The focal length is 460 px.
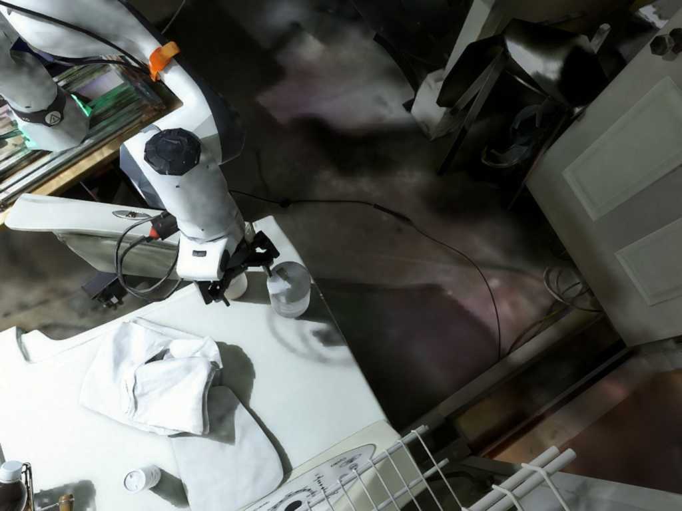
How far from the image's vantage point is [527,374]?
1.75 metres

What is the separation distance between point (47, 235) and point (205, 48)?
1195 mm

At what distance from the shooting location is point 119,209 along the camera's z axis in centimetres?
112.0

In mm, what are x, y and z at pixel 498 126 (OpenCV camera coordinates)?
(805, -662, 2348)

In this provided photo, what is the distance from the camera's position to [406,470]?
833mm

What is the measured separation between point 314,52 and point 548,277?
5.320ft

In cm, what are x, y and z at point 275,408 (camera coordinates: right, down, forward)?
(-13.4, 31.2, 93.7)

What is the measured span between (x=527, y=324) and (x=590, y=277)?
0.32 meters

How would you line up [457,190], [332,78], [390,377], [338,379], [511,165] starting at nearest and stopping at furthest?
[338,379] < [390,377] < [511,165] < [457,190] < [332,78]

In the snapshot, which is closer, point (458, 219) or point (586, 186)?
point (586, 186)

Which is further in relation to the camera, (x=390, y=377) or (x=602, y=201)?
(x=390, y=377)

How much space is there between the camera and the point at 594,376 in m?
1.76

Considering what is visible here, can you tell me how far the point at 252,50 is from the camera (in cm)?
237.5

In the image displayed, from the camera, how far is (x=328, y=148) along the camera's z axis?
87.22 inches

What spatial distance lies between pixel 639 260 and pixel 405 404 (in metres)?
1.01

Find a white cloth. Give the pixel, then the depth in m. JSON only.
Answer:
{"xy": [124, 372], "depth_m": 0.875}

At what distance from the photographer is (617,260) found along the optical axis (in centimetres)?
172.8

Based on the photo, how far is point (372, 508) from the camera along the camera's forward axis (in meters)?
0.77

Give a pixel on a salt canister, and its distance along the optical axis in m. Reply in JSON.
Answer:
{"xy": [296, 295], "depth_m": 0.881}
